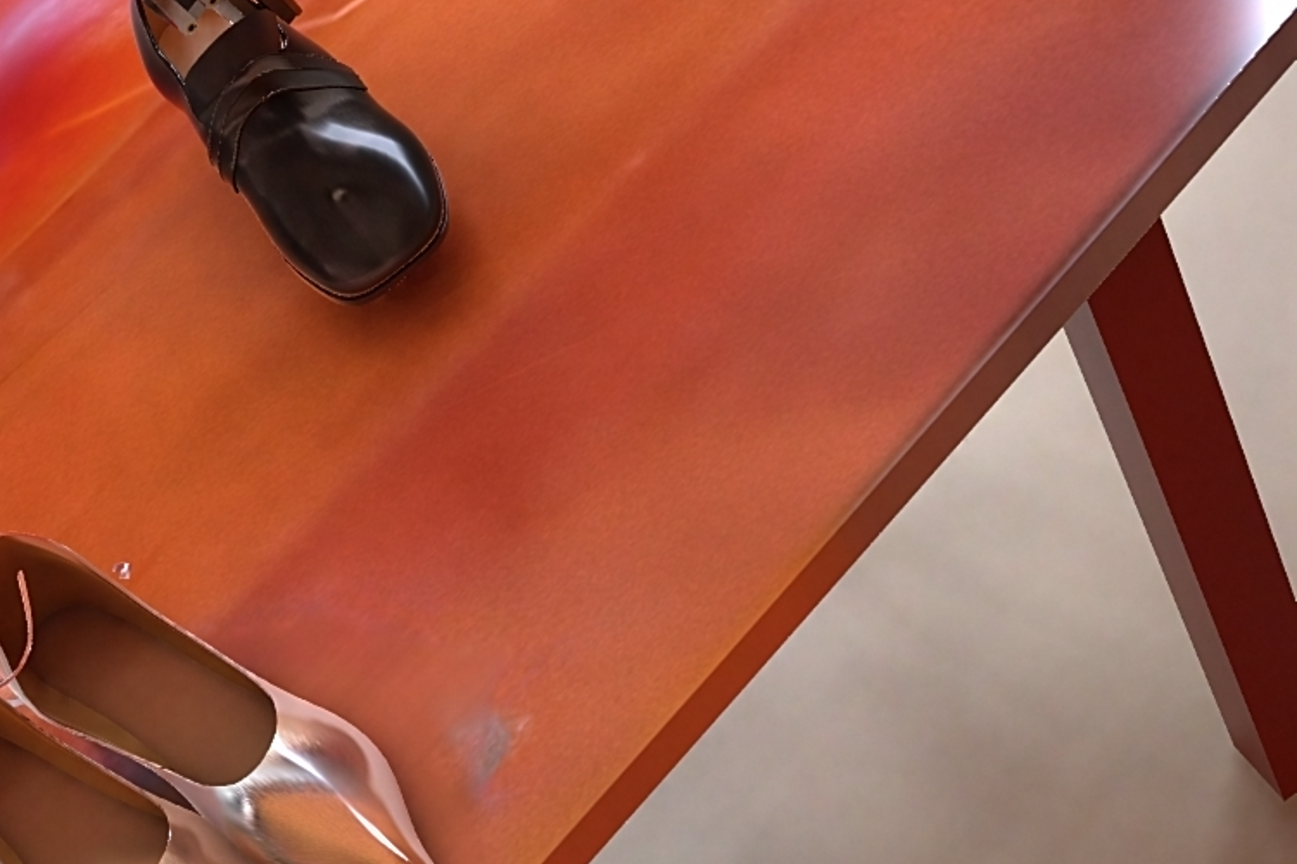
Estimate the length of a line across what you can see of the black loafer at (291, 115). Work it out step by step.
True size ≈ 9.4 cm
Edges: (218, 172), (353, 69)
Size in pixels = √((353 − 218)² + (172 − 69)²) = 170 px
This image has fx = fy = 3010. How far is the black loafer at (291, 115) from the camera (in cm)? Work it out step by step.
Depth = focal length × true size ÷ size in pixels = 3010 × 9.4 ÷ 170 = 166.4 cm
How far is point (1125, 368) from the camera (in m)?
1.665
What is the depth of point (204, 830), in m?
1.402
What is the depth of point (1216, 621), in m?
1.860
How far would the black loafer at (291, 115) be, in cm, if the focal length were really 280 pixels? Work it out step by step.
Depth = focal length × true size ÷ size in pixels = 280 × 9.4 ÷ 170 = 15.5 cm
